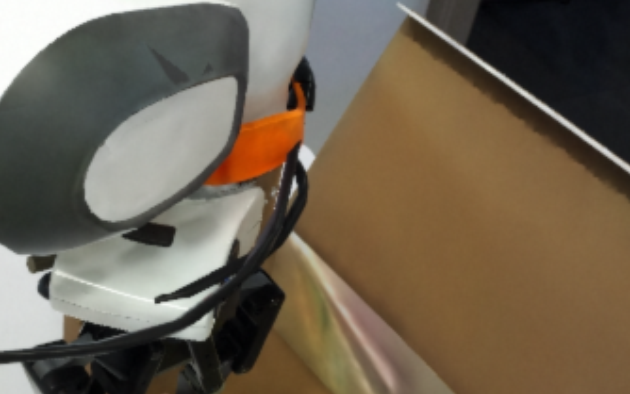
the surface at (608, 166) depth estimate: 0.66 meters
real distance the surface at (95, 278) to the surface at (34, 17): 0.12 meters
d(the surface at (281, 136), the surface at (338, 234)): 0.38 meters
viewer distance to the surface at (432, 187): 0.73 meters
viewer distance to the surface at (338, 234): 0.78 meters
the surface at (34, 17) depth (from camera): 0.29 meters
